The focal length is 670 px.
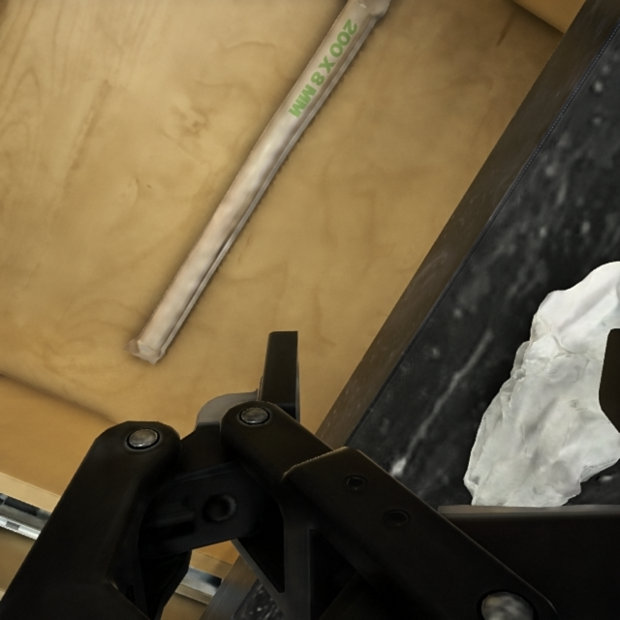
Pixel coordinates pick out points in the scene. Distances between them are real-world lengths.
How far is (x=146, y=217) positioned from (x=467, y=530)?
318 millimetres

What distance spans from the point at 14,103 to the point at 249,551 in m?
0.32

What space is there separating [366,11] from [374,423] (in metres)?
0.20

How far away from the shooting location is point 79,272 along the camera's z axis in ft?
1.28

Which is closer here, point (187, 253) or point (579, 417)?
point (579, 417)

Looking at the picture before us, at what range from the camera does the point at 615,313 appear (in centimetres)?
18.6

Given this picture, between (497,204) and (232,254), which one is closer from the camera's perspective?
(497,204)

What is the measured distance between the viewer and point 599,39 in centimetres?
21.2

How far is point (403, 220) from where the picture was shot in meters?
0.38

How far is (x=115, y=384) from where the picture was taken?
418 millimetres

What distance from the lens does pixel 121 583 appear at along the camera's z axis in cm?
8.7

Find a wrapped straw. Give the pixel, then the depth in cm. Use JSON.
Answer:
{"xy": [196, 270], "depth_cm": 37.8}

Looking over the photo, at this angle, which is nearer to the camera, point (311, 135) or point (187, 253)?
point (311, 135)

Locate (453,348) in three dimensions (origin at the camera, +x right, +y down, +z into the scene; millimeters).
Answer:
(53, 14, 245)

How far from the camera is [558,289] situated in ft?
0.78

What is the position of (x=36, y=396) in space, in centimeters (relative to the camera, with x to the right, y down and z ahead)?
(-16.8, 5.3, 41.1)

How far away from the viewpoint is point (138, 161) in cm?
36.6

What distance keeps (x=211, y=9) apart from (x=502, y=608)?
33.2cm
